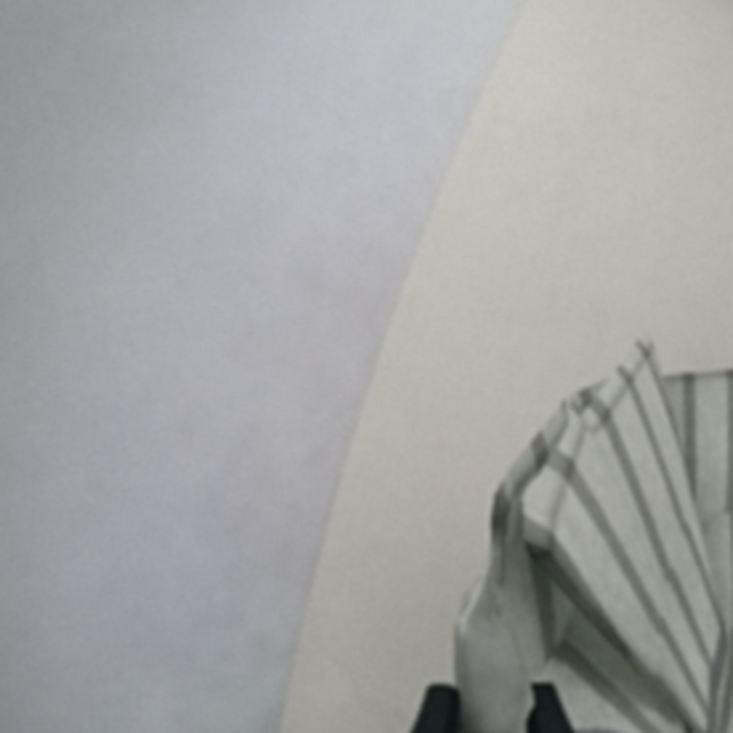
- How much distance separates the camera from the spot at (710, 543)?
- 18.0 cm
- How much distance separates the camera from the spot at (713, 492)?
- 17.8 cm
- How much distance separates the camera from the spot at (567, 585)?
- 9.0 cm
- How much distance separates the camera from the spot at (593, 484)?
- 11.4 cm
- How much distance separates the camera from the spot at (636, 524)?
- 12.7 cm
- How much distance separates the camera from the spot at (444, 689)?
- 7.7 cm
